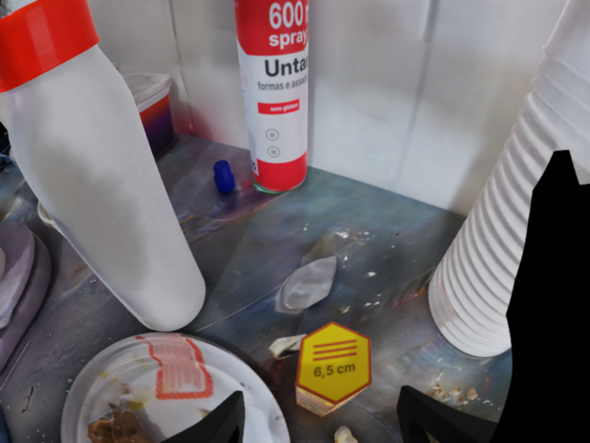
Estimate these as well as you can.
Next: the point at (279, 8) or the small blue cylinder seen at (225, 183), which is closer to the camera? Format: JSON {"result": "point at (279, 8)"}
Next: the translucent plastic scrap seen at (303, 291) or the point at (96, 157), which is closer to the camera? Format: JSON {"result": "point at (96, 157)"}
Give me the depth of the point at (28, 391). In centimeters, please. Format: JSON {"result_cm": 15.8}
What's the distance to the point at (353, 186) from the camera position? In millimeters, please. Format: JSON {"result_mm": 322}
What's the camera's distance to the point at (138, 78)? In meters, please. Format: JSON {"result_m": 0.333}
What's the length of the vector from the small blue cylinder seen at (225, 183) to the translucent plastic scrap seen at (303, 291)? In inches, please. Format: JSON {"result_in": 5.6}
